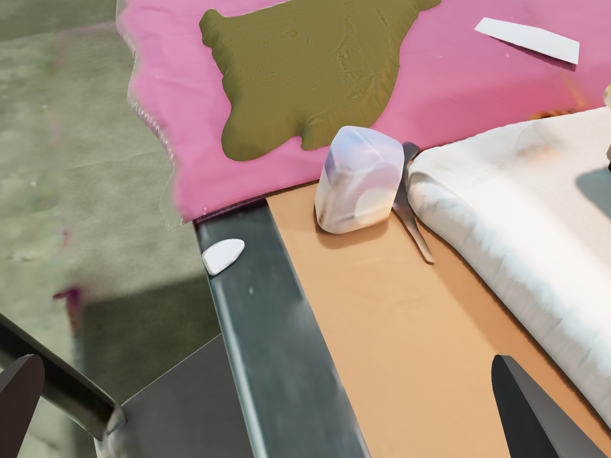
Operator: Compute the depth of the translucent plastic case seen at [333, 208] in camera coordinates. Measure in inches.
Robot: 14.3 inches
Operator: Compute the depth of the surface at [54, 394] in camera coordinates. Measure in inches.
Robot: 21.5 inches
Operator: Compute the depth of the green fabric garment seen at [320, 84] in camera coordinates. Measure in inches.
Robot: 18.9 inches
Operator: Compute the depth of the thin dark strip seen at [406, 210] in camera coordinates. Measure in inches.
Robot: 15.2 inches
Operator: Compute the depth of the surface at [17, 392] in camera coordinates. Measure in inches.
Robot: 3.2 inches
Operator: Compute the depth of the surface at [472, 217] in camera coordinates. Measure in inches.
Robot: 13.7 inches
